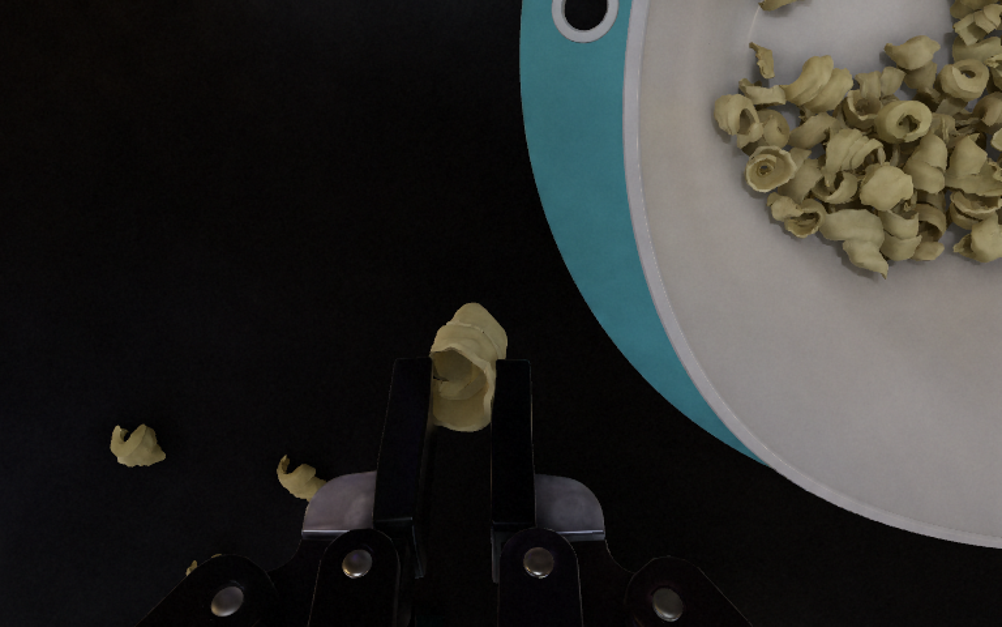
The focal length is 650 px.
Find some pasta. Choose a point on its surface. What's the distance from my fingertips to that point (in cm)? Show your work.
Where the fingertips would meet: pixel (463, 390), depth ~ 13.8 cm
Pasta: pixel (891, 180), depth ~ 27.3 cm
Forward = object depth - fingertip depth = 27.3 - 13.8 = 13.5 cm
Right of the fingertips ~ 17.2 cm
Down from the fingertips ~ -7.2 cm
Total distance = sqrt(forward**2 + right**2 + down**2) = sqrt(13.5**2 + 17.2**2 + (-7.2)**2) = 23.0 cm
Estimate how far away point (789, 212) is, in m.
0.290
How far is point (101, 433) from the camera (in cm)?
36.6
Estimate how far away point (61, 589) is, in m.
0.408
